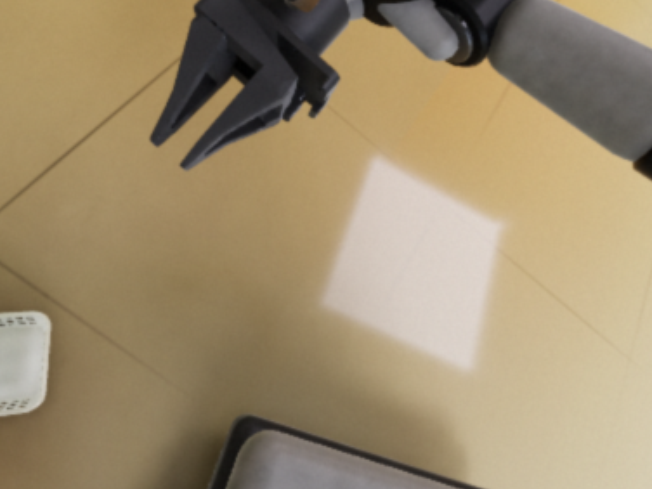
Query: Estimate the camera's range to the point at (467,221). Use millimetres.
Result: About 974 mm.
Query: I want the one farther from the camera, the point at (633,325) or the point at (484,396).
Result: The point at (633,325).
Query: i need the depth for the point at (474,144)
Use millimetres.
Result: About 1036 mm.
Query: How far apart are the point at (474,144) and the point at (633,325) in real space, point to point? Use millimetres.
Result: About 598 mm.
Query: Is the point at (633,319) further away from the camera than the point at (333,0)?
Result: Yes.
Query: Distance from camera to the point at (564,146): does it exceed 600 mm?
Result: Yes.
